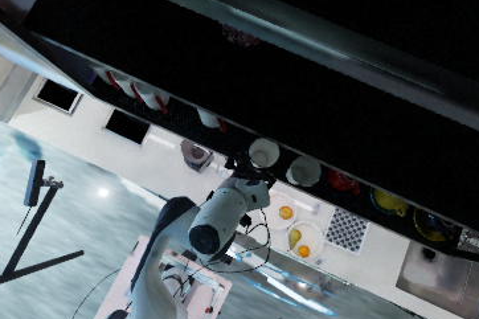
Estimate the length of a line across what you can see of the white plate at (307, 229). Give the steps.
Real size ≈ 21.9 cm
Edges: (285, 240), (324, 240)
Size in the image = 324 - 285 = 39 px
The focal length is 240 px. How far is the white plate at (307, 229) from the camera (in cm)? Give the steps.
Depth = focal length × real size / size in the image = 240 × 21.9 / 39 = 134.8 cm
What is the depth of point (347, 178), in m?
0.74
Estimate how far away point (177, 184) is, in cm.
146.1
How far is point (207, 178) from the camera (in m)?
1.47
